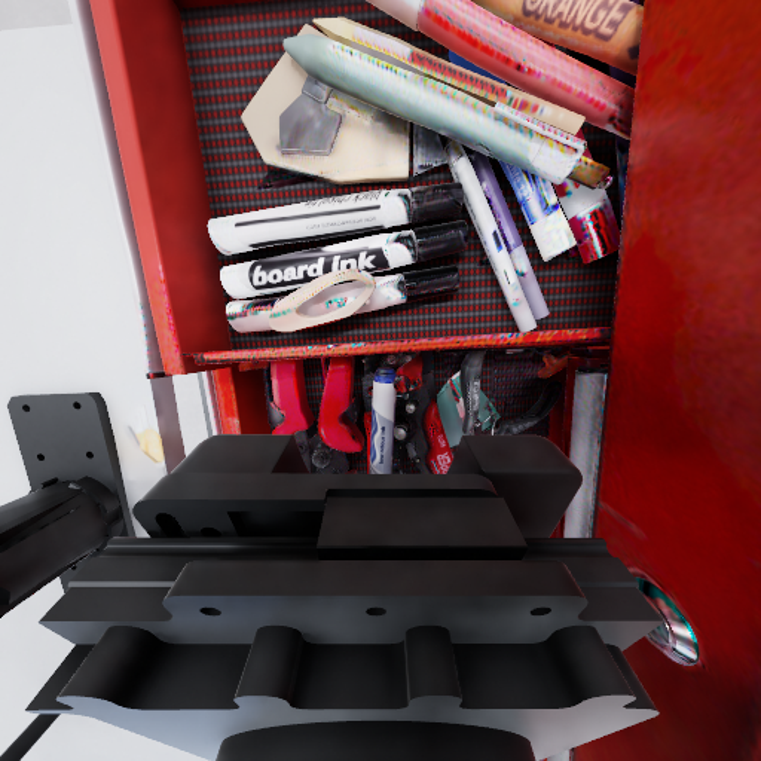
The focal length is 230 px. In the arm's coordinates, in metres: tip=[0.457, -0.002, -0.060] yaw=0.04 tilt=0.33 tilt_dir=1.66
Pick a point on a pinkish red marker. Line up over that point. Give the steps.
Pinkish red marker: at (571, 89)
Spot straight below the gripper: (378, 468)
Gap right in the image ≈ 0.071 m
Gap up in the image ≈ 0.178 m
Image right, in the arm's axes = (cos(yaw), sin(yaw)) = (cos(0.04), sin(0.04)) = (0.999, 0.040)
Image up, in the arm's axes = (-sin(yaw), cos(yaw)) = (-0.040, 0.999)
Move = gap right × image right + gap up × image up = 0.071 × (0.999, 0.040) + 0.178 × (-0.040, 0.999) = (0.064, 0.181) m
Target = tip + move = (0.457, -0.002) + (0.064, 0.181) = (0.521, 0.179) m
Length of the move = √(0.064² + 0.181²) = 0.192 m
Lined up already (within 0.02 m)? 0.192 ≥ 0.02, so no
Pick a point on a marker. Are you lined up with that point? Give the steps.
Marker: at (286, 225)
Spot straight below the gripper: (378, 468)
Gap right in the image ≈ -0.040 m
Gap up in the image ≈ 0.137 m
Image right, in the arm's axes = (cos(yaw), sin(yaw)) = (cos(0.04), sin(0.04)) = (0.999, 0.040)
Image up, in the arm's axes = (-sin(yaw), cos(yaw)) = (-0.040, 0.999)
Move = gap right × image right + gap up × image up = -0.040 × (0.999, 0.040) + 0.137 × (-0.040, 0.999) = (-0.045, 0.135) m
Target = tip + move = (0.457, -0.002) + (-0.045, 0.135) = (0.412, 0.133) m
Length of the move = √((-0.045)² + 0.135²) = 0.142 m
Lined up (within 0.02 m)? 0.142 ≥ 0.02, so no
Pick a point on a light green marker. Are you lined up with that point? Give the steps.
Light green marker: at (446, 115)
Spot straight below the gripper: (378, 468)
Gap right in the image ≈ 0.027 m
Gap up in the image ≈ 0.173 m
Image right, in the arm's axes = (cos(yaw), sin(yaw)) = (cos(0.04), sin(0.04)) = (0.999, 0.040)
Image up, in the arm's axes = (-sin(yaw), cos(yaw)) = (-0.040, 0.999)
Move = gap right × image right + gap up × image up = 0.027 × (0.999, 0.040) + 0.173 × (-0.040, 0.999) = (0.020, 0.174) m
Target = tip + move = (0.457, -0.002) + (0.020, 0.174) = (0.477, 0.172) m
Length of the move = √(0.020² + 0.174²) = 0.175 m
Lined up (within 0.02 m)? 0.175 ≥ 0.02, so no
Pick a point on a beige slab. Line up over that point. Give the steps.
Beige slab: at (355, 146)
Spot straight below the gripper: (378, 468)
Gap right in the image ≈ -0.010 m
Gap up in the image ≈ 0.175 m
Image right, in the arm's axes = (cos(yaw), sin(yaw)) = (cos(0.04), sin(0.04)) = (0.999, 0.040)
Image up, in the arm's axes = (-sin(yaw), cos(yaw)) = (-0.040, 0.999)
Move = gap right × image right + gap up × image up = -0.010 × (0.999, 0.040) + 0.175 × (-0.040, 0.999) = (-0.017, 0.174) m
Target = tip + move = (0.457, -0.002) + (-0.017, 0.174) = (0.440, 0.172) m
Length of the move = √((-0.017)² + 0.174²) = 0.175 m
Lined up already (within 0.02 m)? 0.175 ≥ 0.02, so no
